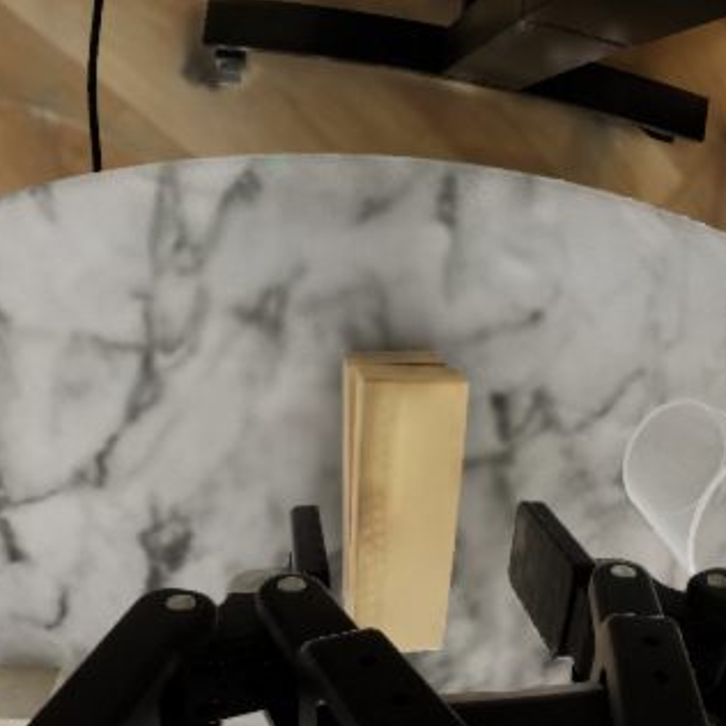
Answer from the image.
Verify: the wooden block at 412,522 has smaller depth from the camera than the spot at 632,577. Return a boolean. false
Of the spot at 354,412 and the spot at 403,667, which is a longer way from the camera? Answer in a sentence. As for the spot at 354,412 and the spot at 403,667, the farther away is the spot at 354,412.
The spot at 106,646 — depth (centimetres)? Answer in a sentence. In camera coordinates, the spot at 106,646 has a depth of 9.5 centimeters.
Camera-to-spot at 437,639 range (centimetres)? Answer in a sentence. The estimated depth of the spot at 437,639 from the camera is 18.4 centimeters.
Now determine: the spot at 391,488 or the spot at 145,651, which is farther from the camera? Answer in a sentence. Of the spot at 391,488 and the spot at 145,651, the one with the larger depth is the spot at 391,488.
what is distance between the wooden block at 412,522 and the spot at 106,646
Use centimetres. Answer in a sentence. Between the wooden block at 412,522 and the spot at 106,646, the distance is 9.4 centimeters.
